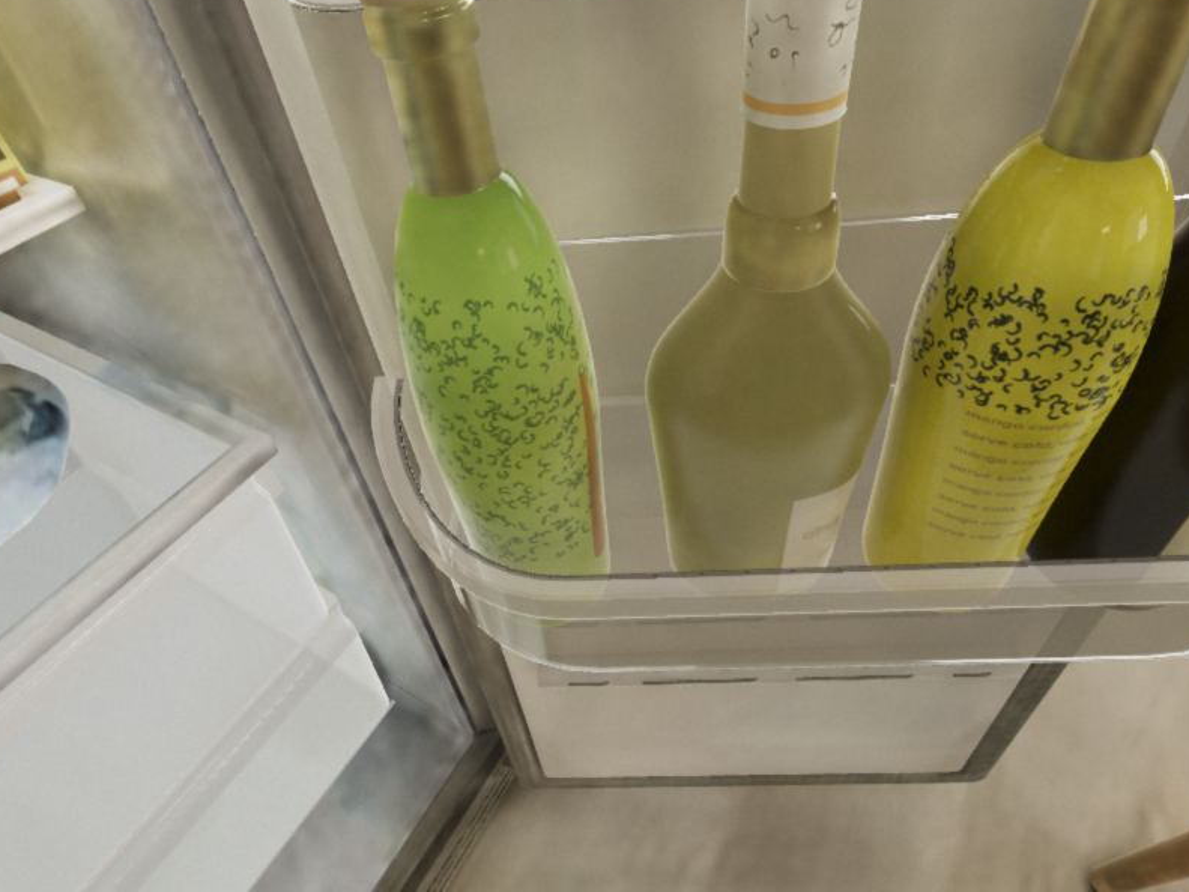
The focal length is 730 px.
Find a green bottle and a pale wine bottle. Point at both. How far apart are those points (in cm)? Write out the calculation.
Green bottle: pixel (484, 373), depth ~ 22.9 cm
Pale wine bottle: pixel (806, 352), depth ~ 23.6 cm
Difference across the image ~ 10.4 cm
Depth difference = 23.6 - 22.9 = 0.7 cm
Total distance = sqrt(difference across the image**2 + depth difference**2) = sqrt(10.4**2 + 0.7**2) = 10.4 cm
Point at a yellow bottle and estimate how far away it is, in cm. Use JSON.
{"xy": [1071, 260], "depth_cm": 20.5}
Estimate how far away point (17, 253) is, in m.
0.601
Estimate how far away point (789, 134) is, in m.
0.194
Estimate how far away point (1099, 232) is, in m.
0.201
